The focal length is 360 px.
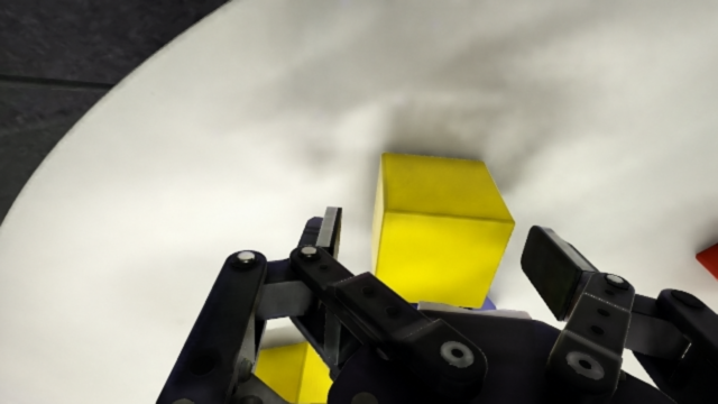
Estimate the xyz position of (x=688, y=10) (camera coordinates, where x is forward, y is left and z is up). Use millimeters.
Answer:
(134, -122, 71)

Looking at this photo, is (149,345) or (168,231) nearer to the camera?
(168,231)

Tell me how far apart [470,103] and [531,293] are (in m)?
0.13

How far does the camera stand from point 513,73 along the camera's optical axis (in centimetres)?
15.0

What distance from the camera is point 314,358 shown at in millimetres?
265

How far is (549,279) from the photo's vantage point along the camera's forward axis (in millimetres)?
140

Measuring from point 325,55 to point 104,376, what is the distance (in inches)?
12.95

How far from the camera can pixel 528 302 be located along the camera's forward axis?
230 millimetres

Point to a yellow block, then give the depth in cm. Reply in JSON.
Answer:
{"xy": [415, 239], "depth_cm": 14.0}

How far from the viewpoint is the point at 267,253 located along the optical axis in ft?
0.70

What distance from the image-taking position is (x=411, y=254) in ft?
0.47

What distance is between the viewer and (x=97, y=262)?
8.90 inches

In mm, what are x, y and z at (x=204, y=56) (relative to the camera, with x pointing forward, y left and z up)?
(152, 65, 61)

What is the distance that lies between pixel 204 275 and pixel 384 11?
0.603 ft

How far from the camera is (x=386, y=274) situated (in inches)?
5.94

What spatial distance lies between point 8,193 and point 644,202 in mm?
1557

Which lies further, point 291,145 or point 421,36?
point 291,145

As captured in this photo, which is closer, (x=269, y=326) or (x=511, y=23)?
(x=511, y=23)
